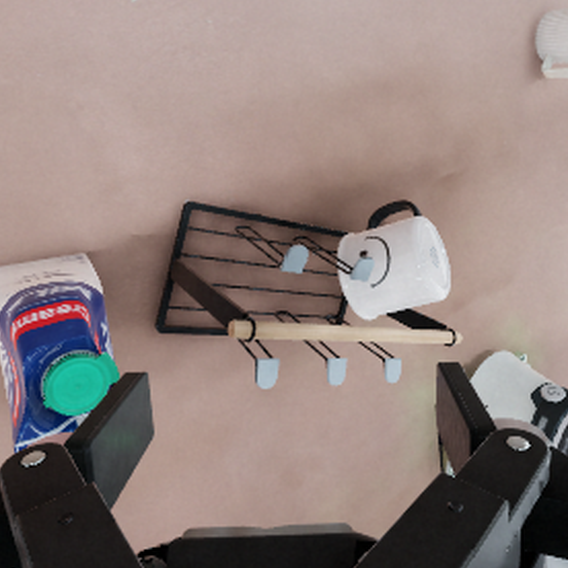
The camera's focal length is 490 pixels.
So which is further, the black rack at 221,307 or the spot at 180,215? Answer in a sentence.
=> Of the black rack at 221,307 and the spot at 180,215, the camera is farther from the spot at 180,215.
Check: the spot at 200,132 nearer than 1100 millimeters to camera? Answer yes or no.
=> Yes
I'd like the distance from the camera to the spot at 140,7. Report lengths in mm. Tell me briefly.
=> The depth of the spot at 140,7 is 415 millimeters.
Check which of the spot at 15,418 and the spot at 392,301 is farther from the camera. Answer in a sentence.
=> When the spot at 15,418 and the spot at 392,301 are compared by camera distance, the farther is the spot at 392,301.
